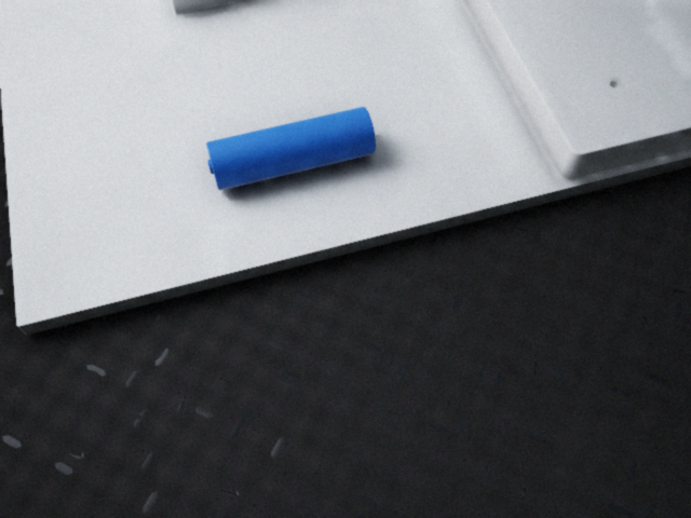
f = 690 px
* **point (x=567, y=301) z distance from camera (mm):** 204
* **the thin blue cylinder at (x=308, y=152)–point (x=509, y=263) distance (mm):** 69
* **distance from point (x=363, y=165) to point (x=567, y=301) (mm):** 75
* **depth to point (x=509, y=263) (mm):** 210
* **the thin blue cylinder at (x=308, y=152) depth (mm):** 207
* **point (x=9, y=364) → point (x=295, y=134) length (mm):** 105
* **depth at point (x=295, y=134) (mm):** 207
